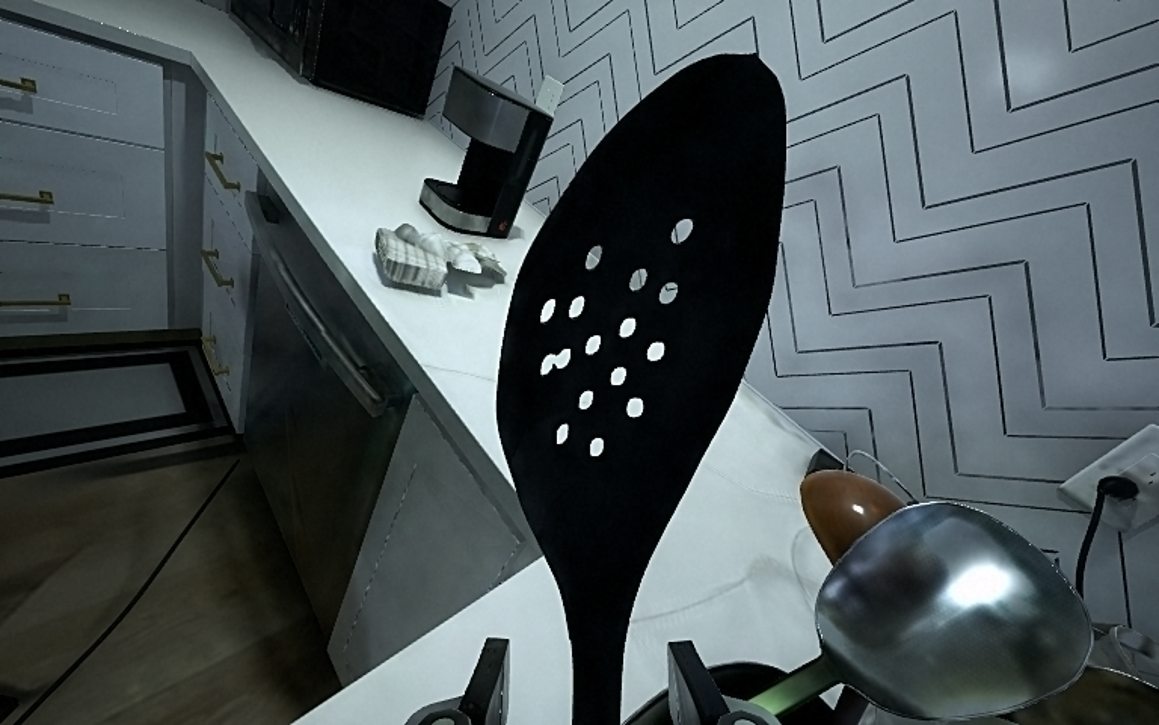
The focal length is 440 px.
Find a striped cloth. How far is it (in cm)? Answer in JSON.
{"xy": [459, 252], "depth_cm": 65.6}
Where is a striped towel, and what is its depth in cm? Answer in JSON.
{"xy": [391, 249], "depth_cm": 59.3}
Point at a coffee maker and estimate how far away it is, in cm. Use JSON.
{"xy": [500, 115], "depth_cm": 73.9}
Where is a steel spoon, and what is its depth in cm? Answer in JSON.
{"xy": [980, 642], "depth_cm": 18.4}
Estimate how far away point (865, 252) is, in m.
0.748
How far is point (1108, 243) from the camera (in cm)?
57.7
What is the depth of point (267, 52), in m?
1.261
